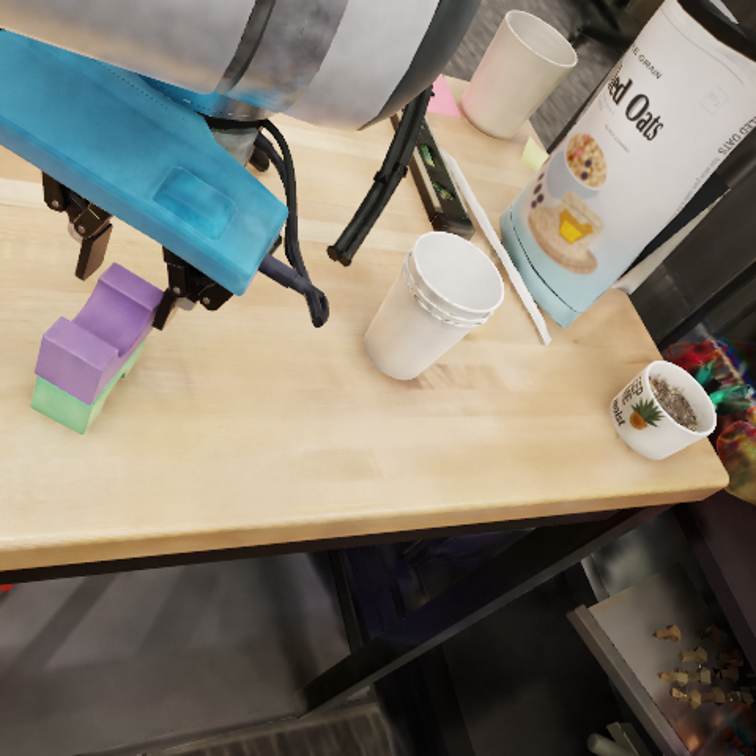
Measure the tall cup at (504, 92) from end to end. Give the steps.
Real size: about 14.7 cm
Endpoints: (480, 130), (550, 25)
Apparent size = sqrt((550 - 480)^2 + (130 - 25)^2) = 126 px
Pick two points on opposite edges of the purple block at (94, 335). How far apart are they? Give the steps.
Real size: about 8.3 cm
Endpoints: (54, 385), (141, 278)
Apparent size = sqrt((141 - 54)^2 + (385 - 278)^2) = 138 px
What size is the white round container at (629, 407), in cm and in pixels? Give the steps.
Real size: about 7.5 cm
Endpoints: (632, 381), (691, 444)
Apparent size = sqrt((691 - 632)^2 + (444 - 381)^2) = 86 px
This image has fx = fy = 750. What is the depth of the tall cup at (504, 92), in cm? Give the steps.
Distance from the camera = focal length * real size / apparent size = 750 * 14.7 / 126 = 87.5 cm
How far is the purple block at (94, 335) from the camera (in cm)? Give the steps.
Distance from the camera = focal length * real size / apparent size = 750 * 8.3 / 138 = 45.1 cm
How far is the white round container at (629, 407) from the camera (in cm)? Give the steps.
Distance from the camera = focal length * real size / apparent size = 750 * 7.5 / 86 = 65.4 cm
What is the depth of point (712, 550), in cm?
107.3
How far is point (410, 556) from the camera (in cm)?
169.1
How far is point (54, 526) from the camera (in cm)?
43.3
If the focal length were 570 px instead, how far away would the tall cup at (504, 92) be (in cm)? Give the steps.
Distance from the camera = focal length * real size / apparent size = 570 * 14.7 / 126 = 66.5 cm
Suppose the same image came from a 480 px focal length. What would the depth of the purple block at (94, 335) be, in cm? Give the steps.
Distance from the camera = focal length * real size / apparent size = 480 * 8.3 / 138 = 28.9 cm
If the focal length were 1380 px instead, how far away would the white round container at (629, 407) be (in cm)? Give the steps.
Distance from the camera = focal length * real size / apparent size = 1380 * 7.5 / 86 = 120.3 cm
